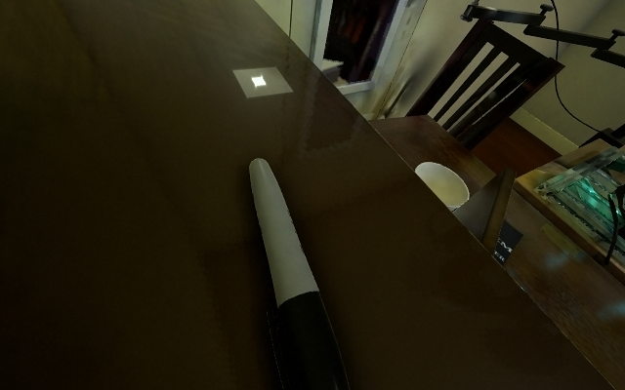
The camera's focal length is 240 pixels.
Operator: Is the marker pen at (284, 257) or the spot at pixel (362, 163) the nearer one? Answer in JSON.
Robot: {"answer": "marker pen at (284, 257)"}
Operator: Please tell me the depth of the chair at (541, 69) as seen from the camera. Measure in centimeters. No need to be exact. Answer in JSON.
Robot: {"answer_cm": 72}
Operator: Can you tell how far the spot at pixel (354, 129) is from the camera? Measure in centimeters. No need to be exact. Answer in JSON.
Robot: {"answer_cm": 20}
Operator: is the spot at pixel (348, 265) more distant from the lens than the spot at pixel (284, 27)
Answer in JSON.
Robot: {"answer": false}
